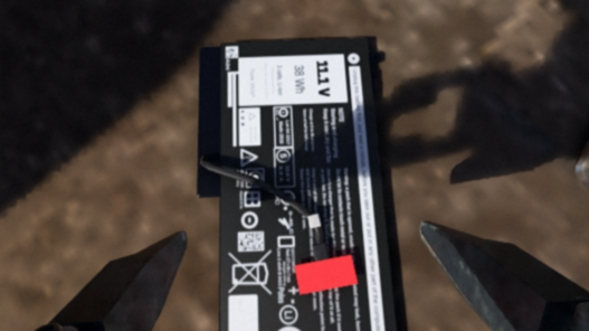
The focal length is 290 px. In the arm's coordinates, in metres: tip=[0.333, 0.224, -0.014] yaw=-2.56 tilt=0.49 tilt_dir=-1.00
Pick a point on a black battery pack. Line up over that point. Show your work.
Black battery pack: pixel (330, 141)
Where the gripper would land: (299, 222)
Error right in the picture ~ 0.019 m
Error up in the picture ~ 0.042 m
Picture right, in the arm's axes = (cos(yaw), sin(yaw)) = (cos(-2.56), sin(-2.56)) = (-0.836, -0.549)
Picture up, in the arm's axes = (-sin(yaw), cos(yaw)) = (0.549, -0.836)
Move = error right * picture right + error up * picture up = 0.019 * (-0.836, -0.549) + 0.042 * (0.549, -0.836) = (0.007, -0.046) m
New position = tip + move = (0.333, 0.224) + (0.007, -0.046) = (0.340, 0.178) m
Distance to move = sqrt(0.007**2 + (-0.046)**2) = 0.047 m
Lined up to begin with (within 0.02 m)? 0.047 >= 0.02, so no
